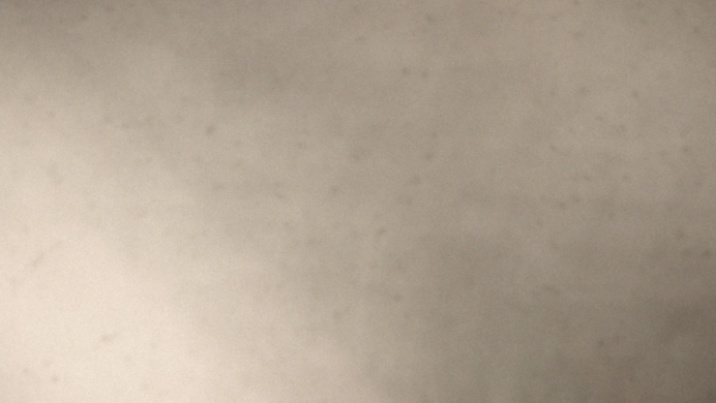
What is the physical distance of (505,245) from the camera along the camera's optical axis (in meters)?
0.22

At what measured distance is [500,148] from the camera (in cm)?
23.4

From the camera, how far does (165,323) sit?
217mm

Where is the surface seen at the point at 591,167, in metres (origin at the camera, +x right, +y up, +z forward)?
(0.053, 0.008, 0.230)

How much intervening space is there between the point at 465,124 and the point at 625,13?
5.1cm

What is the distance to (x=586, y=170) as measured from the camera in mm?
230

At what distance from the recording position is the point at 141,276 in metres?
0.22

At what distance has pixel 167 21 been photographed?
0.833 ft

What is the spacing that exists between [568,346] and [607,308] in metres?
0.01

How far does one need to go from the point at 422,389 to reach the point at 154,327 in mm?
59

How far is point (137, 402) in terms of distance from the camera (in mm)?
209

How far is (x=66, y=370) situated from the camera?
0.21m

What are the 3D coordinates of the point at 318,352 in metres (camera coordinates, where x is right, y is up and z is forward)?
(-0.008, -0.032, 0.213)

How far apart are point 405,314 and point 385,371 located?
13 millimetres

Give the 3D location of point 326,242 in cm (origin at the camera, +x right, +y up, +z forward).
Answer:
(-0.7, -0.9, 22.4)

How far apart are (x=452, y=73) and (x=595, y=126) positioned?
1.41 inches

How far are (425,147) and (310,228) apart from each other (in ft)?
0.11

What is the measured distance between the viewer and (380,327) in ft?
0.70
